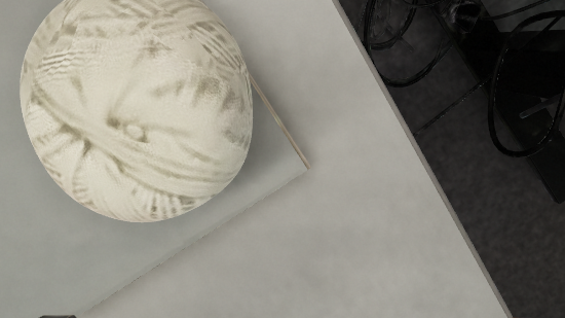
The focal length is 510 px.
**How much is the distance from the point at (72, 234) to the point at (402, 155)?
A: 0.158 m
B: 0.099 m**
A

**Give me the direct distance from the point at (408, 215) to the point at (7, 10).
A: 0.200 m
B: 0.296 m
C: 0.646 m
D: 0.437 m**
A

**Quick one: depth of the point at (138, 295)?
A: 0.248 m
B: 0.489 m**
A

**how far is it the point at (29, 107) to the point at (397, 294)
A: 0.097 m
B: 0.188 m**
B

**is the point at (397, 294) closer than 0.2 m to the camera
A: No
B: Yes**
A

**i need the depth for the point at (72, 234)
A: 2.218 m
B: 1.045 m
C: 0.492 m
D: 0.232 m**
D

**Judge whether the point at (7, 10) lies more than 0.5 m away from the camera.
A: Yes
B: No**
B

